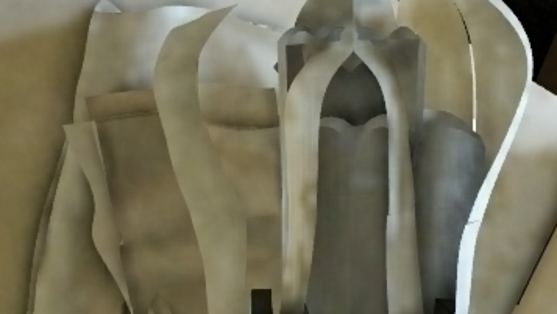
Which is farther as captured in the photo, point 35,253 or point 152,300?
point 35,253

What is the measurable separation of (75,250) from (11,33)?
129 mm

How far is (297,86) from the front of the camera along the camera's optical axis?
14.3cm

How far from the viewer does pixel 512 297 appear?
0.413 meters

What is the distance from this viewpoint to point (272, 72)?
0.310 meters

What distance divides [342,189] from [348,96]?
3.5 centimetres

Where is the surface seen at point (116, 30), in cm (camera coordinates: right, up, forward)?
(-8.8, 6.7, 26.5)

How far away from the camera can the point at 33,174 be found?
28.8cm

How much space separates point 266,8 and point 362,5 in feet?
0.569

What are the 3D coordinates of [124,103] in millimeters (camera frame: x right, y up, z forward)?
(-78, 25, 243)

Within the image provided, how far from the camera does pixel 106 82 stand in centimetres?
26.3

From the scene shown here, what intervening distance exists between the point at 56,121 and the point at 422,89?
0.228m

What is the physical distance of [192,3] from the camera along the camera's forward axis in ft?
1.012

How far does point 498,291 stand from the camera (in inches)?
16.04

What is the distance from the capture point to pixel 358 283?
0.168m

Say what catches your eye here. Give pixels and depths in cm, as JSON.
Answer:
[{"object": "cloth", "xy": [409, 203], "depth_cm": 14.4}]
